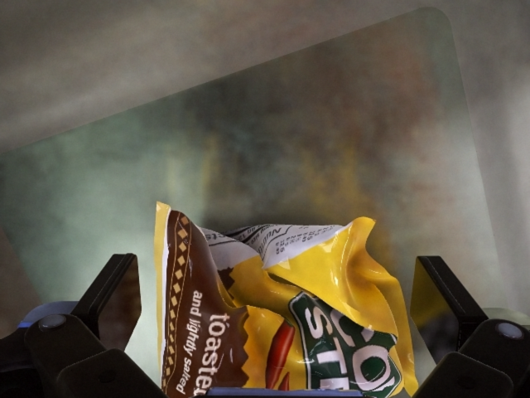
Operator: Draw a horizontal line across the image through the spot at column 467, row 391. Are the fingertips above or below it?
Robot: Above
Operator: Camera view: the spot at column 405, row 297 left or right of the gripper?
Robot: Right
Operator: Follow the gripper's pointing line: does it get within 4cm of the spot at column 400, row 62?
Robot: No
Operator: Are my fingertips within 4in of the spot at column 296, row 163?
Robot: Yes
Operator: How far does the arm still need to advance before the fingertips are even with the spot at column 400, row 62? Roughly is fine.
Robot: 0.06m
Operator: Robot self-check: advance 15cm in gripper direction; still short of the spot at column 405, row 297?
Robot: No
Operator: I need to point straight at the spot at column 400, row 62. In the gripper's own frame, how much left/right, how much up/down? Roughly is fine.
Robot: 0.05m right, 0.06m up
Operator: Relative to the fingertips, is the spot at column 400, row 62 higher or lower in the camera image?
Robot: Higher
